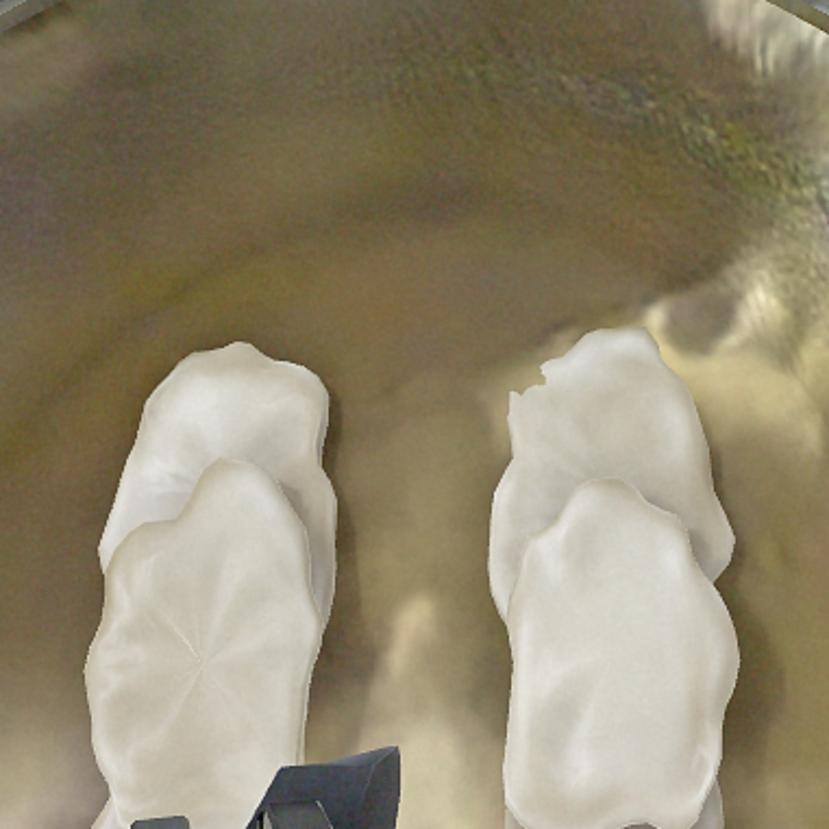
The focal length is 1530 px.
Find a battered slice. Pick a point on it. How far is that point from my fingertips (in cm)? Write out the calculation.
Where the fingertips would meet: pixel (617, 759), depth ~ 23.0 cm
Battered slice: pixel (586, 588), depth ~ 31.5 cm
Ahead = object depth - fingertip depth = 31.5 - 23.0 = 8.5 cm
Right of the fingertips ~ 0.2 cm
Down from the fingertips ~ -1.5 cm
Straight-line distance = sqrt(ahead**2 + right**2 + down**2) = sqrt(8.5**2 + 0.2**2 + (-1.5)**2) = 8.6 cm
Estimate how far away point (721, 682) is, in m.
0.306
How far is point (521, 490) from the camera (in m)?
0.334
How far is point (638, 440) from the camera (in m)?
0.338
